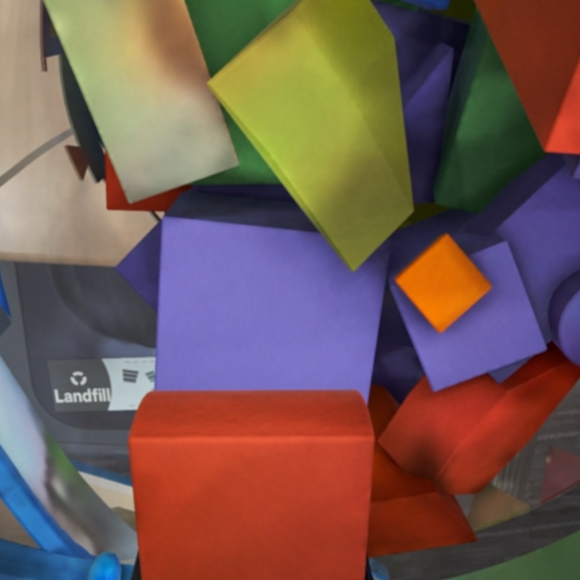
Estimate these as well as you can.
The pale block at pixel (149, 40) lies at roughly 21.3 centimeters from the camera.
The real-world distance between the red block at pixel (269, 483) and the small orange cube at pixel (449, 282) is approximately 12.5 centimeters.
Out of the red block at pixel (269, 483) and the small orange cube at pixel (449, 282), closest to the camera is the red block.
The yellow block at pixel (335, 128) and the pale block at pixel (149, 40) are 5.4 centimeters apart.
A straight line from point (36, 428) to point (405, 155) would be 14.3 centimeters long.
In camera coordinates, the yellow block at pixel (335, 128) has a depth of 21.4 centimeters.
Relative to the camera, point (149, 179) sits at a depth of 23.0 centimeters.
